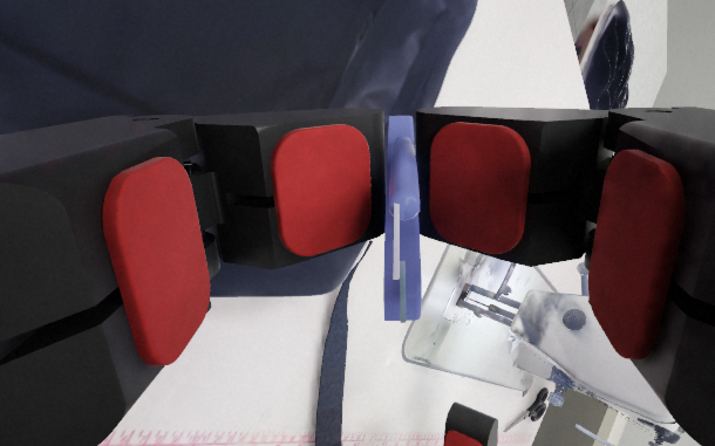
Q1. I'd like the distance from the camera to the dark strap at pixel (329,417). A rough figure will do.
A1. approximately 34 centimeters

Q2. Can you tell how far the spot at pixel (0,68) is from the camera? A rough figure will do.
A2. approximately 16 centimeters

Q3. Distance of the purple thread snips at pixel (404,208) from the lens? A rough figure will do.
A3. approximately 11 centimeters

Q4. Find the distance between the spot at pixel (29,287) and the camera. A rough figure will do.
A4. approximately 6 centimeters

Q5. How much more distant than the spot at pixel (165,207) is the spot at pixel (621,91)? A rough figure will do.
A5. approximately 121 centimeters

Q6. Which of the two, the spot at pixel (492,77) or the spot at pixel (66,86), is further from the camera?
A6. the spot at pixel (492,77)

